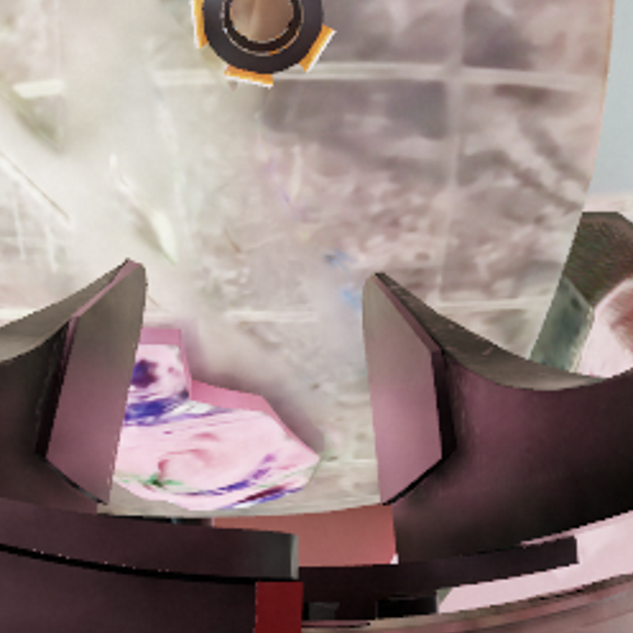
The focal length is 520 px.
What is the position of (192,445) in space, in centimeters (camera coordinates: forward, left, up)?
(30.9, 7.4, -8.1)

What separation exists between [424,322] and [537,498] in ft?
0.169

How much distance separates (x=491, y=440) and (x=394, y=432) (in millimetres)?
45

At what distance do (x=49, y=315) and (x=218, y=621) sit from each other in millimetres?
83

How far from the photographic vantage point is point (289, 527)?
1.783m

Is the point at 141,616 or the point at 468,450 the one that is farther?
the point at 468,450

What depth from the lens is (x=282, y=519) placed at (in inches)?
68.88

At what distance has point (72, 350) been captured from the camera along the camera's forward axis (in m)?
0.088

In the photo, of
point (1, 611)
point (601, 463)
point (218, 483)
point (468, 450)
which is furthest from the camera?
point (218, 483)

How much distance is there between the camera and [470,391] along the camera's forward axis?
0.082 metres

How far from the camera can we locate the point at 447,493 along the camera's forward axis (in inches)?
3.57

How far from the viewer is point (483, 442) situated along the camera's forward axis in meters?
0.077

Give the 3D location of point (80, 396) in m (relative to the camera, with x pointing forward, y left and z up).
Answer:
(0.094, 0.045, -0.017)

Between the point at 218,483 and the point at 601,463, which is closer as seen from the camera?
the point at 601,463

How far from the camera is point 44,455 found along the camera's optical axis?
0.077 meters

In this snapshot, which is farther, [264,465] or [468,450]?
[264,465]

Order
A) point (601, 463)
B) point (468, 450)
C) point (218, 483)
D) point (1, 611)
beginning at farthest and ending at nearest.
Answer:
point (218, 483)
point (468, 450)
point (601, 463)
point (1, 611)

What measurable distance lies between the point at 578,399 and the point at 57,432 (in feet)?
0.262

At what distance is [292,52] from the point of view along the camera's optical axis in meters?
0.137

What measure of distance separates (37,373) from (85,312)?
19 mm

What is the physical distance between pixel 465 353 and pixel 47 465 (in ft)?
0.256

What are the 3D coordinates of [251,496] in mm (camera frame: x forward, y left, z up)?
(377, 46, -137)

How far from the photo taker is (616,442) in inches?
1.80
